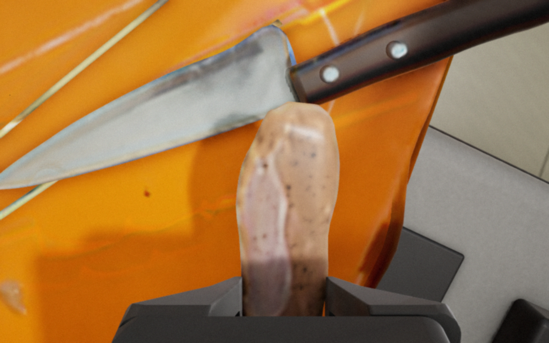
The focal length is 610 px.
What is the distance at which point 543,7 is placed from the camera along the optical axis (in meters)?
0.26

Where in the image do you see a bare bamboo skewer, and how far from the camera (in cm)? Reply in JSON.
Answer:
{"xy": [123, 35], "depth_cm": 27.5}

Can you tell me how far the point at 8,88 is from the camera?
28.3 cm

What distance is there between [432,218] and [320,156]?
67.0cm

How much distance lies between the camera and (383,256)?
29.4 cm

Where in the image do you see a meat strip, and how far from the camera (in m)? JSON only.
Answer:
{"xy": [288, 217], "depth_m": 0.204}

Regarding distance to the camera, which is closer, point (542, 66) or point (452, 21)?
point (452, 21)

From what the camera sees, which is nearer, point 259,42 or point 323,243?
point 323,243

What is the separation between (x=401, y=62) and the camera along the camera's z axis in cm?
26.5

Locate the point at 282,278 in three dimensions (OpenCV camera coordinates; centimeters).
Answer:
(0.3, 3.6, 20.7)

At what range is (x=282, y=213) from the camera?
203 mm

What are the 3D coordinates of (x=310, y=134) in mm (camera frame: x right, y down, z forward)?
(12, -12, 200)

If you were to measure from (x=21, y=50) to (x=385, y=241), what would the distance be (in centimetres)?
19.1

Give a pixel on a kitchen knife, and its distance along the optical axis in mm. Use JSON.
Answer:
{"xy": [256, 66], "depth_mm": 274}

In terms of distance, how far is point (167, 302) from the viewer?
141mm

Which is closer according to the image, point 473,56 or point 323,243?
point 323,243

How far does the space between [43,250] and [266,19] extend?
15.2cm

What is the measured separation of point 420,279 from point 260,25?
0.64 meters

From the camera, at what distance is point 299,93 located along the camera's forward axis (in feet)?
0.87

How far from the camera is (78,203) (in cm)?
29.0
